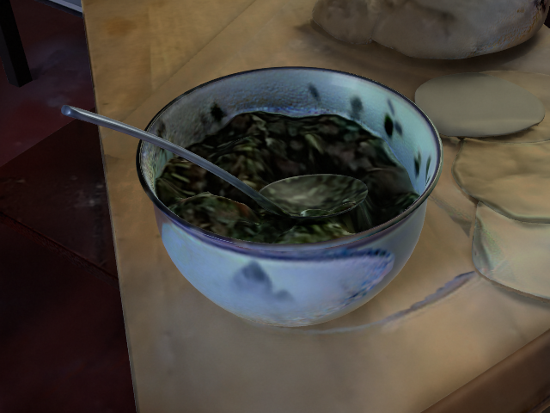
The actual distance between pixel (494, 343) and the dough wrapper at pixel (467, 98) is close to 22.3 centimeters.
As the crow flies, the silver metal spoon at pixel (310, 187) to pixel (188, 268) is 8.2 centimeters.
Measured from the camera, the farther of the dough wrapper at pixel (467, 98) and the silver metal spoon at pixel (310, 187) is the dough wrapper.
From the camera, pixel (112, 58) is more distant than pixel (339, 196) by 24.0 centimeters.
